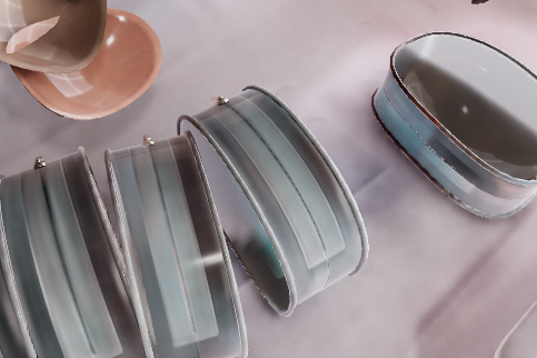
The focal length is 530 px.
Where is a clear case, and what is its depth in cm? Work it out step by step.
Location: (247, 172)
Edges: (217, 96), (330, 284)
Size in pixels = sqrt((330 - 217)^2 + (284 - 96)^2) = 219 px
True size: about 15.2 cm
Depth = focal length * true size / size in pixels = 530 * 15.2 / 219 = 36.8 cm
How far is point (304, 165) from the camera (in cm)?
34.1
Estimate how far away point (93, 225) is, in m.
0.32
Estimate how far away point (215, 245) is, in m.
0.31
